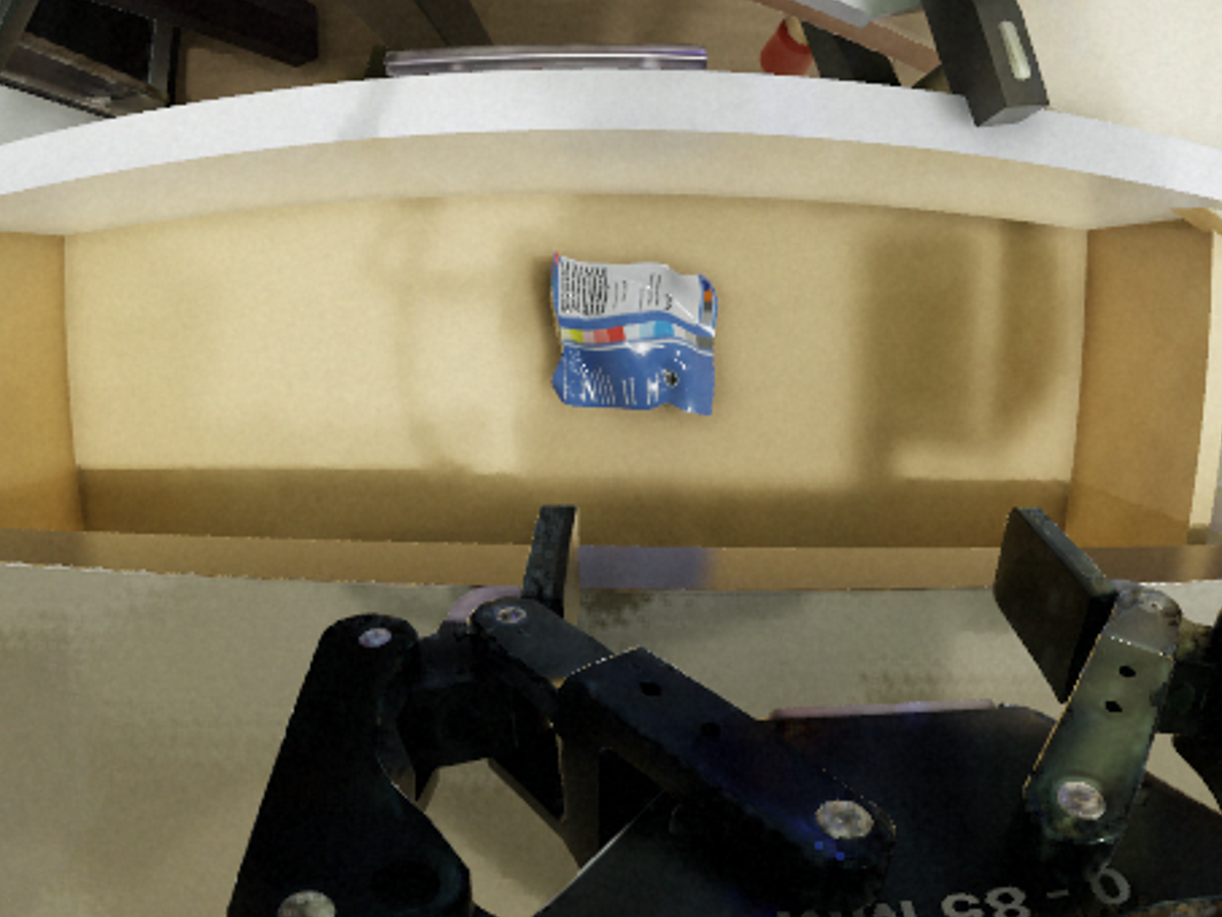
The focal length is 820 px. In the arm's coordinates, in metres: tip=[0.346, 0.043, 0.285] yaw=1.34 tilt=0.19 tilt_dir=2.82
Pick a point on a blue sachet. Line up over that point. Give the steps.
Blue sachet: pixel (605, 311)
Going straight down, the gripper lands at: (703, 413)
Offset right in the image ~ -0.042 m
Offset up in the image ~ 0.045 m
Image right, in the arm's axes = (cos(yaw), sin(yaw)) = (cos(1.34), sin(1.34)) = (0.229, 0.973)
Image up, in the arm's axes = (-sin(yaw), cos(yaw)) = (-0.973, 0.229)
Move = offset right * image right + offset up * image up = -0.042 * (0.229, 0.973) + 0.045 * (-0.973, 0.229) = (-0.053, -0.031) m
Target = tip + move = (0.346, 0.043) + (-0.053, -0.031) = (0.293, 0.012) m
Length of the move = sqrt((-0.053)**2 + (-0.031)**2) = 0.061 m
Lined up before the move (within 0.02 m)? 0.061 >= 0.02, so no
